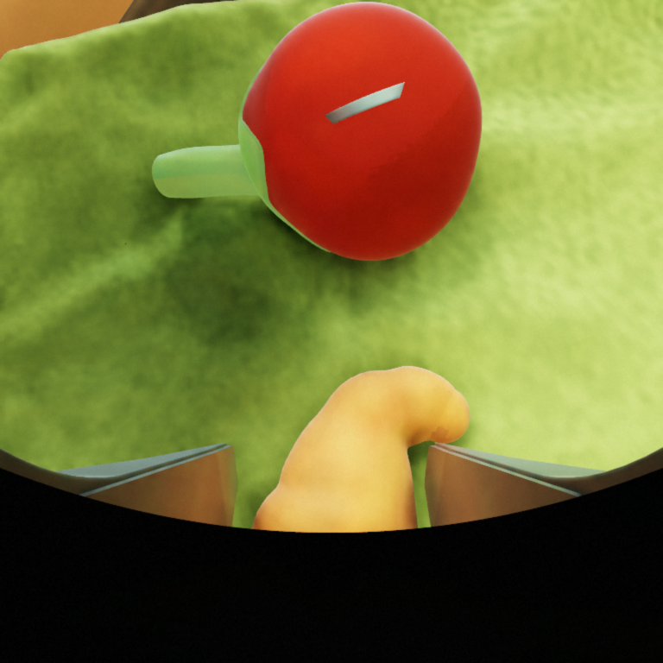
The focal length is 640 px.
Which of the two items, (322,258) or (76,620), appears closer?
(76,620)

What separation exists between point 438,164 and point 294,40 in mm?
36

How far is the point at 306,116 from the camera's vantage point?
115mm

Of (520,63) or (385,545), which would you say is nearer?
(385,545)

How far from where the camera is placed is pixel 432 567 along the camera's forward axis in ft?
0.06

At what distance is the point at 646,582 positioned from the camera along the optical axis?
18 millimetres

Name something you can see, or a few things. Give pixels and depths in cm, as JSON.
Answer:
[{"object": "red toy tomato", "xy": [396, 161], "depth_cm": 11.7}]

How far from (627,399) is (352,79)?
9.2 cm

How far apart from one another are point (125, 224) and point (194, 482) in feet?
0.30

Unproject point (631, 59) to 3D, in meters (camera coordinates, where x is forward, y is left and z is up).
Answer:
(0.170, -0.080, 0.073)

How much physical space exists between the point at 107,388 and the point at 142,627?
141 millimetres

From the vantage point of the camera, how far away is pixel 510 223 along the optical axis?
159 millimetres

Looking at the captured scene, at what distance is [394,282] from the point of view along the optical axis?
0.15m

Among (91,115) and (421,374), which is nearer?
(421,374)

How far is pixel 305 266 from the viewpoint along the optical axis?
157 millimetres

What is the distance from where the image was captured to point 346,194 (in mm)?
120

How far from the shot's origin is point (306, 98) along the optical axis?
11.5 centimetres

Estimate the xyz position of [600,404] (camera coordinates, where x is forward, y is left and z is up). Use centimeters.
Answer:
(14.4, -6.1, -1.6)
